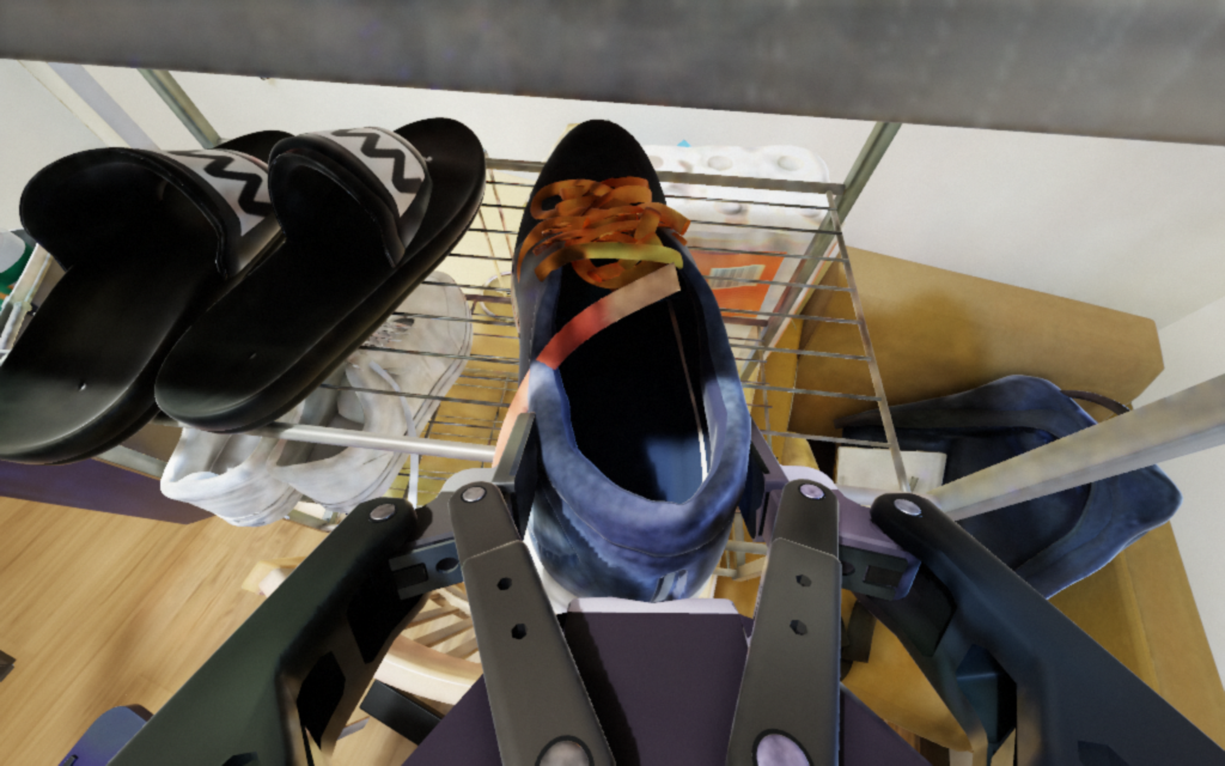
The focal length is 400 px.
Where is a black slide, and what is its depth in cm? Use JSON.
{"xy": [269, 352], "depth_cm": 24.1}
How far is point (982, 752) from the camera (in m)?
0.066
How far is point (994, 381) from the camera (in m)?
0.756
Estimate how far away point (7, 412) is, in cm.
21.8
